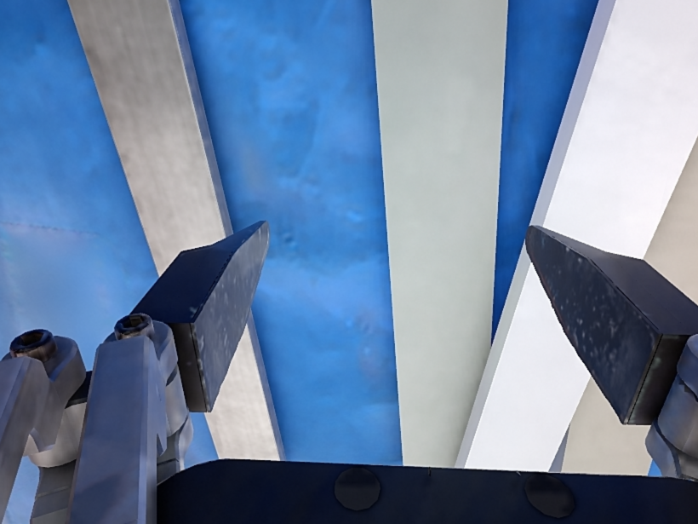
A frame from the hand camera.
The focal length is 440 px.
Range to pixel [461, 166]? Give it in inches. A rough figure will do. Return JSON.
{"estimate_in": 7}

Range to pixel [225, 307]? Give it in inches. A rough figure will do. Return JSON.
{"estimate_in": 4}

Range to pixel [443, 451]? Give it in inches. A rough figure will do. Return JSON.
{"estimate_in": 10}

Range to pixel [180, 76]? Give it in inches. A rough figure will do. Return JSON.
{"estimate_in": 7}

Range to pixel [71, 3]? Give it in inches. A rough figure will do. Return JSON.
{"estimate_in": 6}

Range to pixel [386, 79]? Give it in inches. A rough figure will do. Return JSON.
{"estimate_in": 6}

